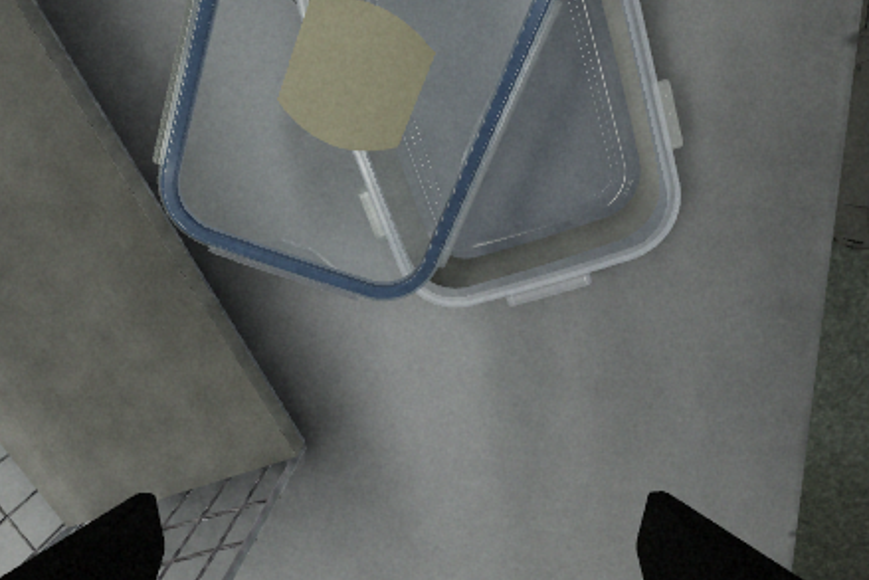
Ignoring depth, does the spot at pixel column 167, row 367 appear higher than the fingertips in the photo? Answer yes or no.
Yes.
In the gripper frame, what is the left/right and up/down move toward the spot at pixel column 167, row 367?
10.8 centimeters to the left / 5.8 centimeters down.
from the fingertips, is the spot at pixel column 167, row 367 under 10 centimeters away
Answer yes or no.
No.
